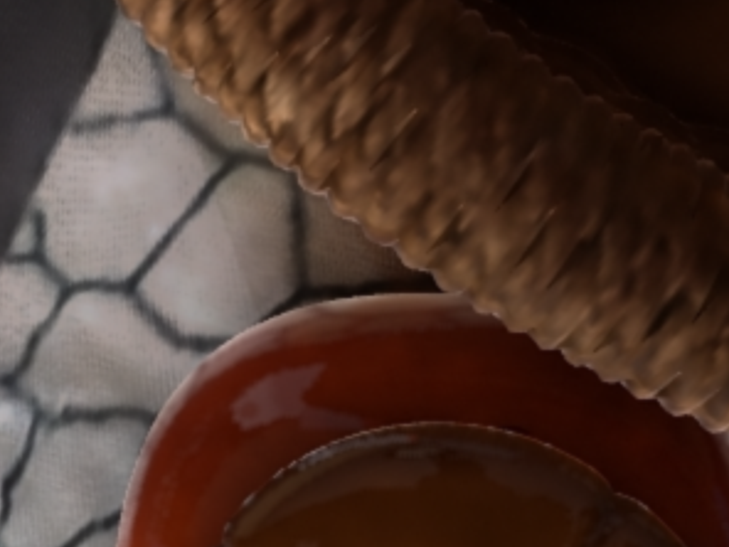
Along the viewing direction, how far away is the point at column 316, row 163?
11.1 centimeters

Report the depth value at the point at column 710, row 153.
15.5 centimeters

Tell me how far into the scene the point at column 279, row 331 sits, measured from the camera.
14.6 centimeters

What's the distance to the point at column 592, row 513 from the camera position?
11.7 centimeters

how far away is the point at column 456, row 112 from the camera in this shot
10.7 centimeters

Distance of the point at column 299, row 89 from the lens?
10.8 centimeters

